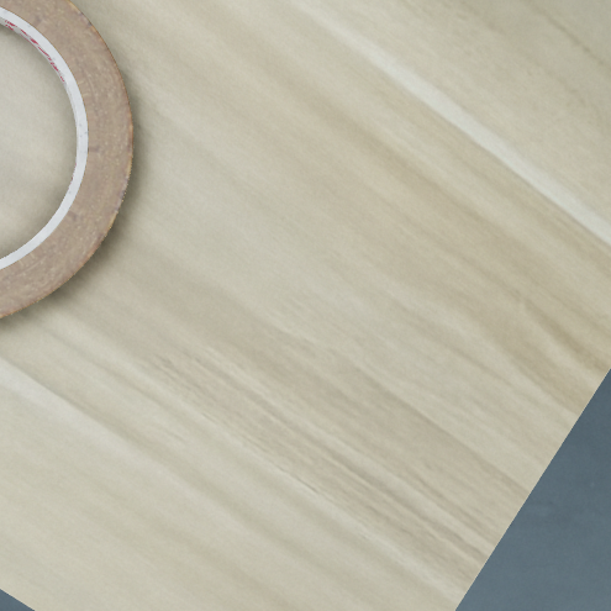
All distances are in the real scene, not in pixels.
> Compute the norm of the vector from pixel 543,136 to pixel 289,490.
5.5 inches.
> distance camera pixel 262,595
16.7 inches.
> What distance separates pixel 289,490 from the camera?
16.8 inches.
